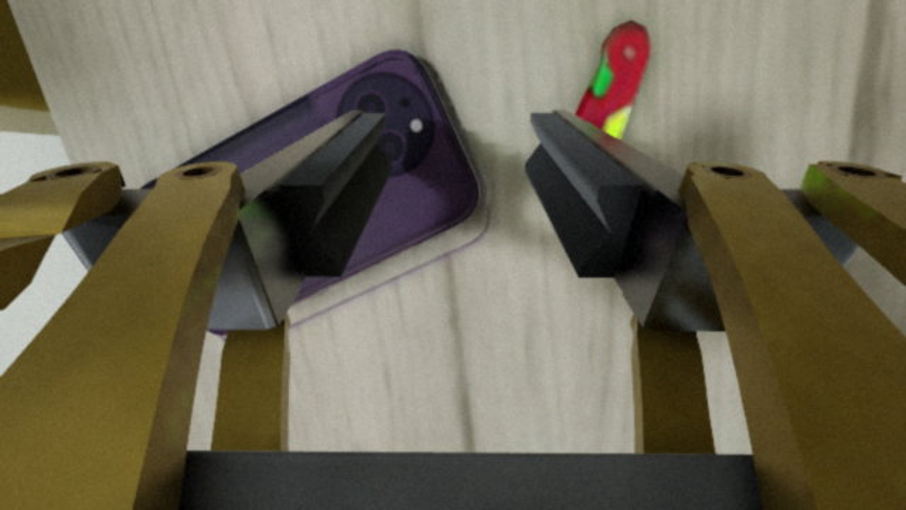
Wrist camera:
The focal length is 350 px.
- range to the spot at pixel (x=317, y=122) from gripper tips (mm): 65
- camera range to the spot at pixel (x=299, y=114) (mm): 147
- end effector lateral offset to the spot at pixel (x=299, y=114) (mm; count right as positive): -67
- sensor-to-spot at pixel (x=459, y=166) distance (mm): 149
